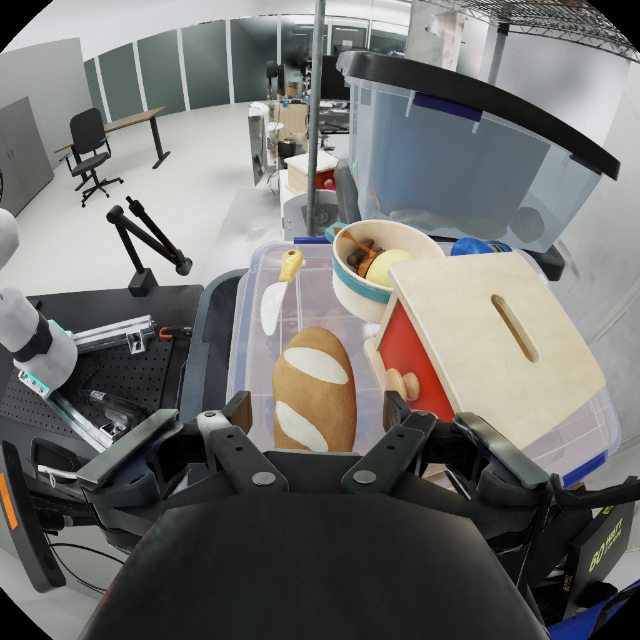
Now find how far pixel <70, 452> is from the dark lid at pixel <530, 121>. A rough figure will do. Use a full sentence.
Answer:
A string stretched from the dark lid at pixel <530, 121> to pixel <70, 452> would measure 92 cm.
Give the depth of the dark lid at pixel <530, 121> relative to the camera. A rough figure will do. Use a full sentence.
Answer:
Relative to the camera, the dark lid at pixel <530, 121> sits at a depth of 26 cm.
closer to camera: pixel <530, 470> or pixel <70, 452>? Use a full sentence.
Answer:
Depth-wise, of pixel <530, 470> and pixel <70, 452>, the nearer is pixel <530, 470>.
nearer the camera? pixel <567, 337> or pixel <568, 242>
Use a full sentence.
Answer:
Out of pixel <567, 337> and pixel <568, 242>, closest to the camera is pixel <567, 337>.
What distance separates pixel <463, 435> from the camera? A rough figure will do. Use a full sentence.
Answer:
The distance between the lens and pixel <463, 435> is 10 cm.
